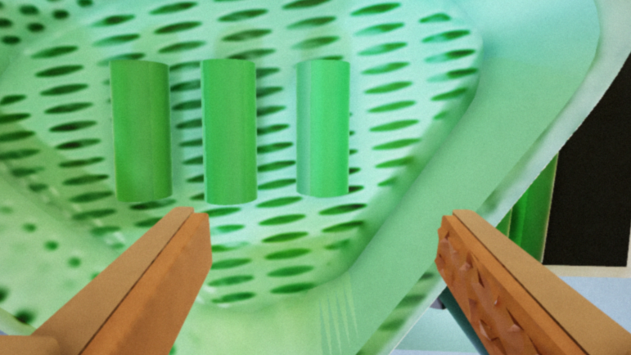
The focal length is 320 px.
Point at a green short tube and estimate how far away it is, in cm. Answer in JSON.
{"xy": [150, 159], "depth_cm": 17.3}
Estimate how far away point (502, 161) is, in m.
0.14
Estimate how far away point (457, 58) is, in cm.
19.0
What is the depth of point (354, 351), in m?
0.15
